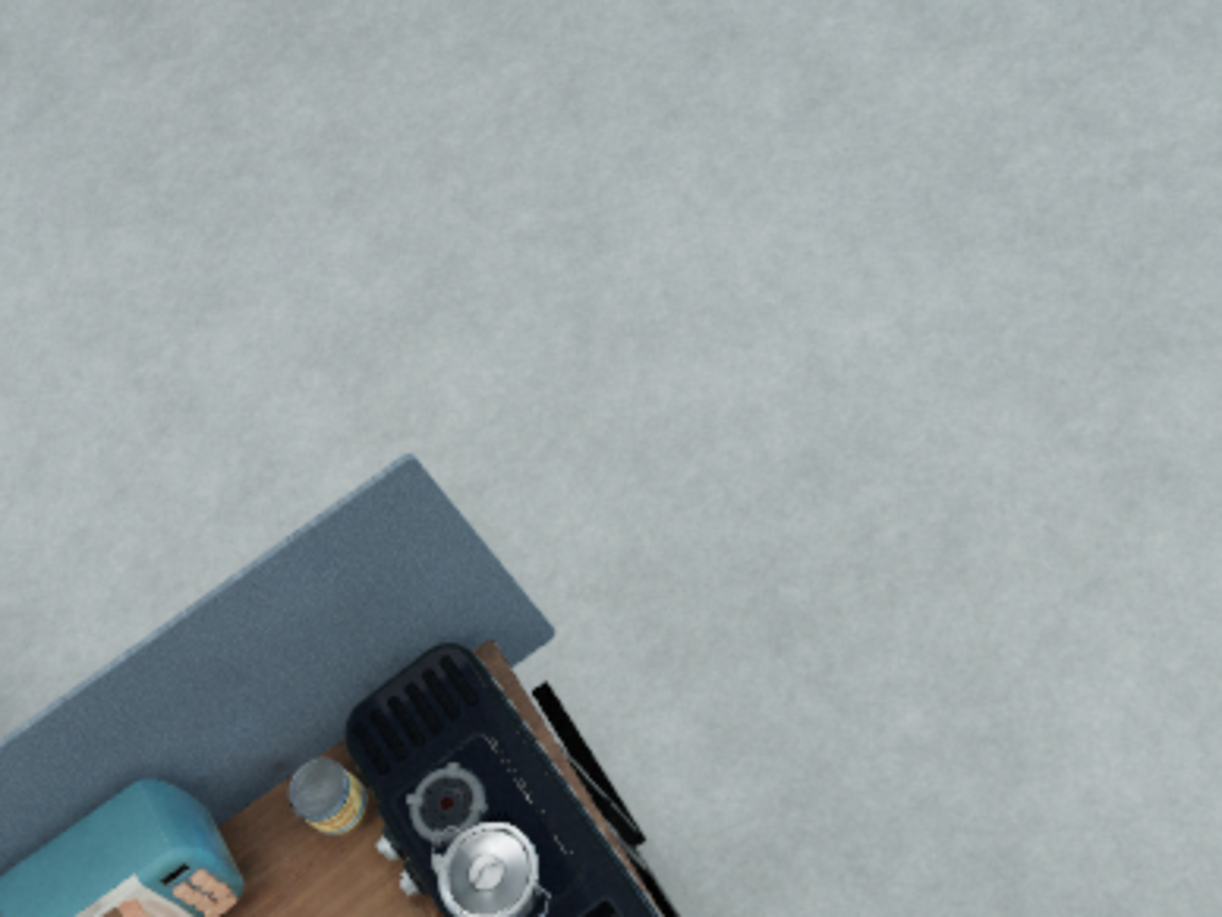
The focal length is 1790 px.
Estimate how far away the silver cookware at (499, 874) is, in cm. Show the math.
Actual span ≈ 9.9 cm
Endpoints: (437, 874), (535, 874)
Span in pixels = 535 - 437 = 98 px
Distance from the camera = focal length × actual span / span in pixels = 1790 × 9.9 / 98 = 180.8 cm
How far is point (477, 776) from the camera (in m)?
1.828
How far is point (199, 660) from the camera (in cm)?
176.5
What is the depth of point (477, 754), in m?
1.840
